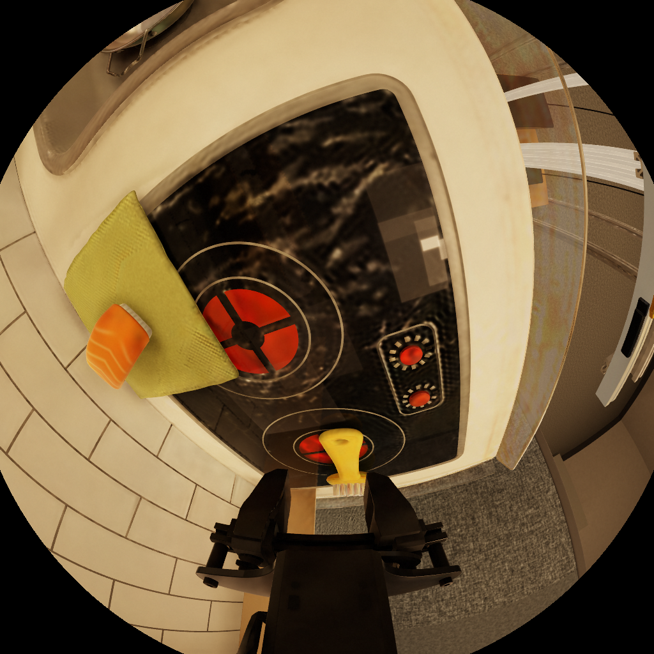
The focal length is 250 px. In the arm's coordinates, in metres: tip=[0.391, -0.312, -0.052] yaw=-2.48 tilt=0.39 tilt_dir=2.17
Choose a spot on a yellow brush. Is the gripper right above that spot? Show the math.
Yellow brush: at (342, 457)
Spot straight below the gripper: (329, 422)
Error right in the image ≈ 0.011 m
Error up in the image ≈ -0.034 m
Image right, in the arm's axes = (cos(yaw), sin(yaw)) = (cos(-2.48), sin(-2.48)) = (-0.789, -0.614)
Image up, in the arm's axes = (-sin(yaw), cos(yaw)) = (0.614, -0.789)
Move = error right · image right + error up · image up = 0.011 · (-0.789, -0.614) + (-0.034) · (0.614, -0.789) = (-0.030, 0.020) m
New position = tip + move = (0.391, -0.312) + (-0.030, 0.020) = (0.361, -0.292) m
Distance to move = √((-0.030)² + 0.020²) = 0.036 m
Lined up (within 0.02 m)? 0.036 ≥ 0.02, so no
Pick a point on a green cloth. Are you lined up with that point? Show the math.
Green cloth: at (182, 346)
Spot straight below the gripper: (329, 422)
Error right in the image ≈ -0.077 m
Error up in the image ≈ 0.062 m
Image right, in the arm's axes = (cos(yaw), sin(yaw)) = (cos(-2.48), sin(-2.48)) = (-0.789, -0.614)
Image up, in the arm's axes = (-sin(yaw), cos(yaw)) = (0.614, -0.789)
Move = error right · image right + error up · image up = -0.077 · (-0.789, -0.614) + 0.062 · (0.614, -0.789) = (0.099, -0.002) m
New position = tip + move = (0.391, -0.312) + (0.099, -0.002) = (0.490, -0.314) m
Distance to move = √(0.099² + (-0.002)²) = 0.099 m
Lined up (within 0.02 m)? 0.099 ≥ 0.02, so no
